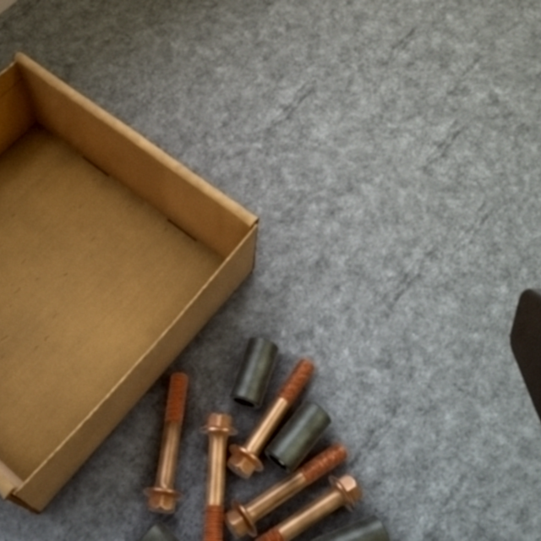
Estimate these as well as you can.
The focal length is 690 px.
Input: Tell me the width of the dark grey sleeve located at x=303, y=419 in the real world. No need to be exact. Spell it out.
Output: two centimetres
Input: Could you check which is nearer to the camera, the dark grey sleeve located at x=303, y=419 or the brown box located at x=36, y=222?
Output: the dark grey sleeve
Input: How long is the dark grey sleeve located at x=303, y=419, as best you can tell? No need to be exact. Spell it out.
Output: four centimetres
